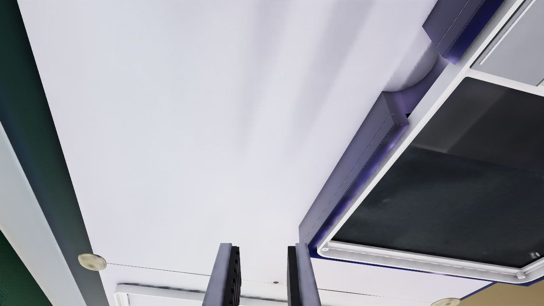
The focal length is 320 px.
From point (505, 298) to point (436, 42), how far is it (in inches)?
35.34

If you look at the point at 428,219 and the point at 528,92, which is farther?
the point at 428,219

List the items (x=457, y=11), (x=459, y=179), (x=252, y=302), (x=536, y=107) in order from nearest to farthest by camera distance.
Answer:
(x=457, y=11)
(x=536, y=107)
(x=459, y=179)
(x=252, y=302)

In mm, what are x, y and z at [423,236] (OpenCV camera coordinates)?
(101, 55, 213)

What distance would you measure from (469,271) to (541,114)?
14.9 cm

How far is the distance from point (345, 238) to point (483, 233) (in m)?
0.089

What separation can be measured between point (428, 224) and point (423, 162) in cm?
6.3

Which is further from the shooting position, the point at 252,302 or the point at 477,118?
the point at 252,302

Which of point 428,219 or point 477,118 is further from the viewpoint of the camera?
point 428,219

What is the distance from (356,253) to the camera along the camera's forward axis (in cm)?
22.3

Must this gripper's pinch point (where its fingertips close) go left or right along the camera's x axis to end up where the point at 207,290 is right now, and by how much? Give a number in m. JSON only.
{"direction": "left", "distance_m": 0.018}

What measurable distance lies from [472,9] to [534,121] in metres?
0.072

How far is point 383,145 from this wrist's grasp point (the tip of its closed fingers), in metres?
0.073

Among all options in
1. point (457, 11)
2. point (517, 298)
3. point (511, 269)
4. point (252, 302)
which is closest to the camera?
point (457, 11)

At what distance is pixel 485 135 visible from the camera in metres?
0.146

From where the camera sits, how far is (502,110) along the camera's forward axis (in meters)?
0.135

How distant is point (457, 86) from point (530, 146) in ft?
0.191

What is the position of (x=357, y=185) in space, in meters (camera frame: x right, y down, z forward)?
(0.043, 0.017, 0.163)

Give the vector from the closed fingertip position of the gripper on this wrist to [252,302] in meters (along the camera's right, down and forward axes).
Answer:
(-0.017, 0.114, 0.216)

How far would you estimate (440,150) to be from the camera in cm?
15.3

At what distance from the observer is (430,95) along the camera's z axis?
124mm

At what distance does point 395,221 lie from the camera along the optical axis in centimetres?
20.0

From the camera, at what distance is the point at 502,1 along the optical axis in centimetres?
9.6

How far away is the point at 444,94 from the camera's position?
0.387 ft

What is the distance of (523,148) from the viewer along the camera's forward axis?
15.1 cm

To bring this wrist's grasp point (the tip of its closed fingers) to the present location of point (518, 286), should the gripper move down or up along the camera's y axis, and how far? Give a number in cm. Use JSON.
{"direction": "down", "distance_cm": 25.6}

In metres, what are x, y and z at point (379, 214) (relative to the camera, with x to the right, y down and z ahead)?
(0.065, 0.037, 0.195)
